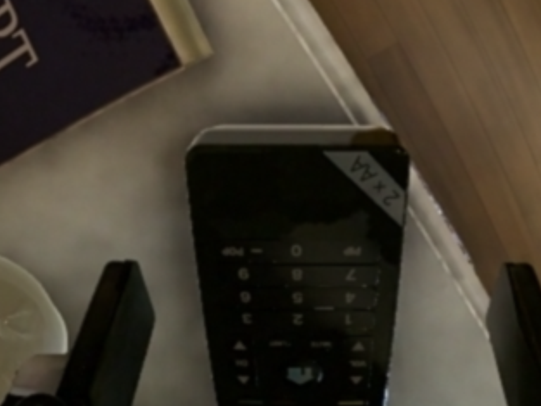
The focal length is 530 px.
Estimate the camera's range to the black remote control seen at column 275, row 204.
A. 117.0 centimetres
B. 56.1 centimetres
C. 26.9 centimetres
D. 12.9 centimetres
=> D
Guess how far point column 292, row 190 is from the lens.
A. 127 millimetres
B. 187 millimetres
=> A
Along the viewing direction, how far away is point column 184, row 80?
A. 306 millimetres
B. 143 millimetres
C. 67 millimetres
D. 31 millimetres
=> B
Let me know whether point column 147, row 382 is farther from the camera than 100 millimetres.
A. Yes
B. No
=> A
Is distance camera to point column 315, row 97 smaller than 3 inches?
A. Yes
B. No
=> B
